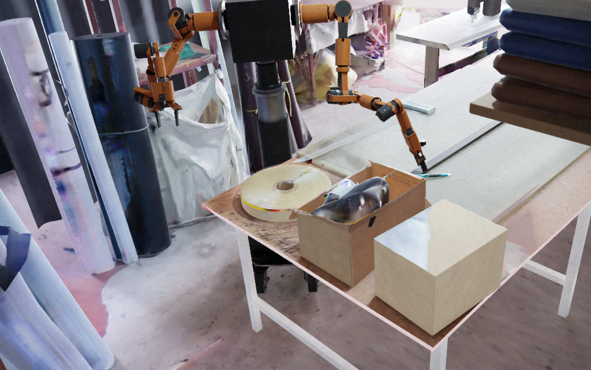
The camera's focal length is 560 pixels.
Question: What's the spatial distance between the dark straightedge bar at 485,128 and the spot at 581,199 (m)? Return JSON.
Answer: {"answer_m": 0.65}

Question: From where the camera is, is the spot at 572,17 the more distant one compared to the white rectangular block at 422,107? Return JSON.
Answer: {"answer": false}

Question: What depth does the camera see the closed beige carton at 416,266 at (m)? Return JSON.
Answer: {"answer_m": 1.61}

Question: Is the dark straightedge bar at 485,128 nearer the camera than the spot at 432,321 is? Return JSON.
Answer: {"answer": false}

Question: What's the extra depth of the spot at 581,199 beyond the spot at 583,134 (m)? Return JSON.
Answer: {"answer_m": 1.19}

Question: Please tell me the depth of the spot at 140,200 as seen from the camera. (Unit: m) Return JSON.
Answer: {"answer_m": 3.35}

